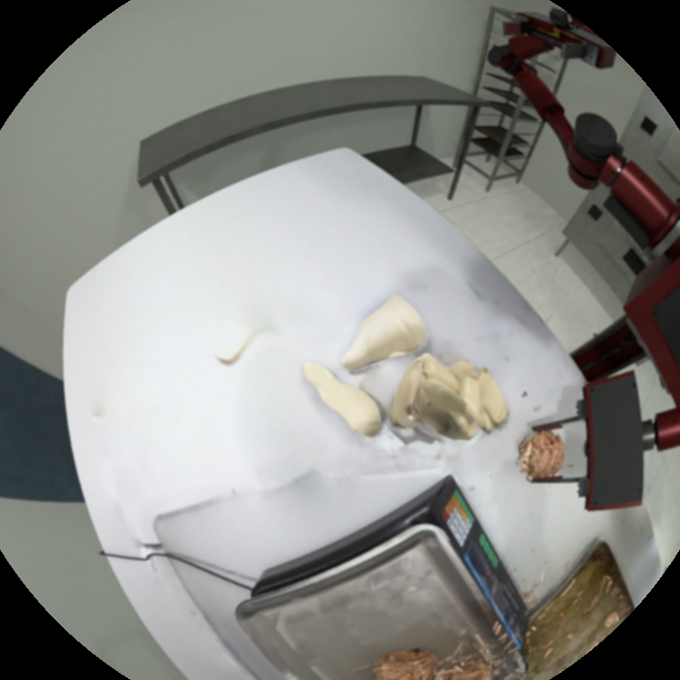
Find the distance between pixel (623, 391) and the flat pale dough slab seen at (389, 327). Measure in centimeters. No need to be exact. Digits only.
35
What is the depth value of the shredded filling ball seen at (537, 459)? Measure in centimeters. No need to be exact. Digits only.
27
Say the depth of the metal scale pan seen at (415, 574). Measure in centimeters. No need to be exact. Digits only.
20
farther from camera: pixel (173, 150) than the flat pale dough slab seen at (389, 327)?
Yes.
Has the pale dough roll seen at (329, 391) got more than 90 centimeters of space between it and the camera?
No.
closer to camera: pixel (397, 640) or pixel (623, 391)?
pixel (397, 640)
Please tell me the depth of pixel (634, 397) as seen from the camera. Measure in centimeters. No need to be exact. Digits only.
18
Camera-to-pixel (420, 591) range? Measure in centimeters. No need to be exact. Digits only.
19
